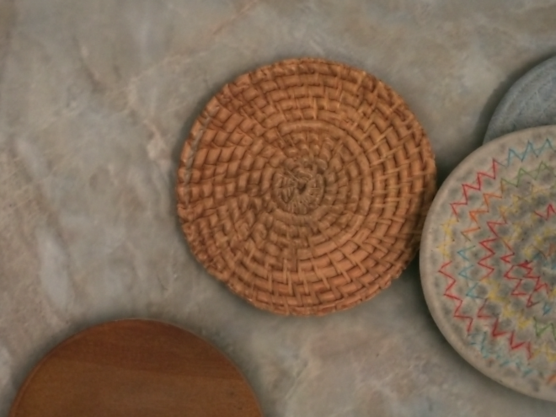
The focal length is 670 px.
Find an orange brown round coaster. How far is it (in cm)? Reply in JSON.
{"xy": [324, 221], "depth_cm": 27.7}
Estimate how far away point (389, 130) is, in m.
0.278
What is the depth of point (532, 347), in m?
0.255
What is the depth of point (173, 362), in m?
0.273
